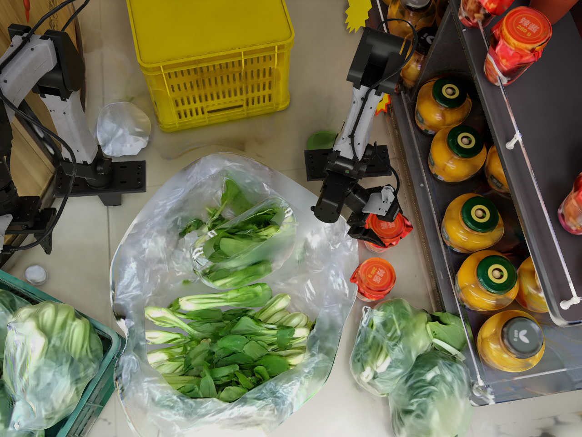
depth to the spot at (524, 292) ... 123 cm
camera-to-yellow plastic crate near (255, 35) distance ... 134 cm
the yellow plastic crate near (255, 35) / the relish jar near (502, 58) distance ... 58 cm
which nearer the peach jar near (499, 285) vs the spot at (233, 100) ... the peach jar near (499, 285)
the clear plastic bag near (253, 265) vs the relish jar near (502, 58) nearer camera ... the relish jar
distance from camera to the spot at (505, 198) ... 142 cm
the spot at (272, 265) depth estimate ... 135 cm
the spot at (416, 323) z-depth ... 128 cm
